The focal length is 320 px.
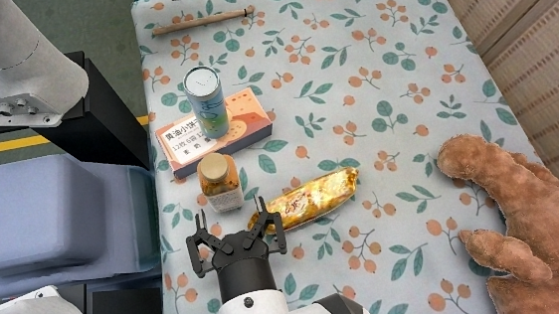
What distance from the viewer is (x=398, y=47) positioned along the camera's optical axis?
0.729m

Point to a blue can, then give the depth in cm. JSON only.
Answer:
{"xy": [210, 124], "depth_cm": 51.4}

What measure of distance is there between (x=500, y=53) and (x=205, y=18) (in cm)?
74.0

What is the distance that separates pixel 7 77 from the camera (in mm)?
517

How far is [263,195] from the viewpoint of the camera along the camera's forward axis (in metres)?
0.590

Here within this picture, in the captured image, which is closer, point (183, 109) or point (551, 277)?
point (551, 277)

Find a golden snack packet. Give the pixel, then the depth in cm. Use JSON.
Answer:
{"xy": [309, 204], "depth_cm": 54.5}

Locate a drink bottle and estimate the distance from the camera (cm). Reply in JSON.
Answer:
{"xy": [214, 192], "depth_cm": 45.4}

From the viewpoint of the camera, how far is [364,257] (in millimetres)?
559

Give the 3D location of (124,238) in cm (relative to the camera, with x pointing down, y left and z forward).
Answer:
(19.8, 37.5, 73.2)

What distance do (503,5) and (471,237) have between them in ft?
1.986

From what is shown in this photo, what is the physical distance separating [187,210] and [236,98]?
0.229 metres

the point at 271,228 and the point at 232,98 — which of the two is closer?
the point at 271,228

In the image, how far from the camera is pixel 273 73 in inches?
27.16

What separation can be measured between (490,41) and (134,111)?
1370 mm

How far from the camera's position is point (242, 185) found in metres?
0.594

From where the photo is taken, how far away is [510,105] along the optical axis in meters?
0.879

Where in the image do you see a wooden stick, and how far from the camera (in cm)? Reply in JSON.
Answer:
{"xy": [180, 26], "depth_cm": 70.8}

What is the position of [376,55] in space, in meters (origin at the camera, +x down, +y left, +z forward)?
(-0.222, -0.207, 0.719)

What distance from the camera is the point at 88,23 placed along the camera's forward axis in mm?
1647

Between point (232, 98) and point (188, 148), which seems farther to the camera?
point (232, 98)
